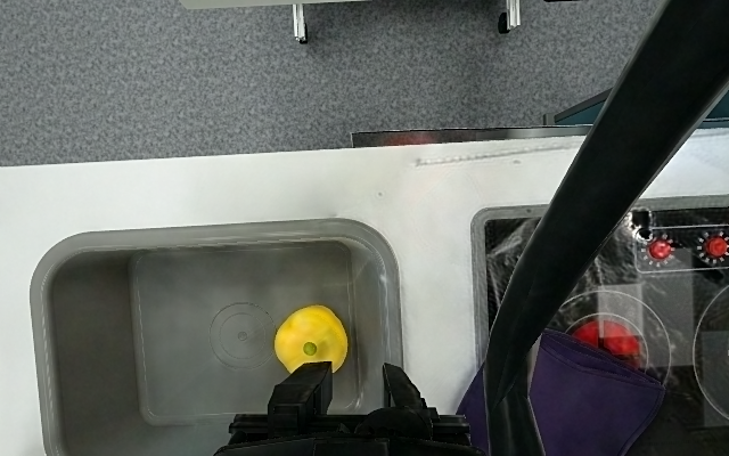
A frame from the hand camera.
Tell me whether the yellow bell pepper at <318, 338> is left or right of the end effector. left
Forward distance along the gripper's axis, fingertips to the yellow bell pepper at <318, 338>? approx. 6.2 cm
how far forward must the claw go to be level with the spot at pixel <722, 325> approx. 4.9 cm
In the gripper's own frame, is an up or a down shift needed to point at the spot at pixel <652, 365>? down
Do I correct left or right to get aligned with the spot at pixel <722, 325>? right
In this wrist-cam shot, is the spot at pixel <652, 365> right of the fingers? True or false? true
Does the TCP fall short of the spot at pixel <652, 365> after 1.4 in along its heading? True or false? true
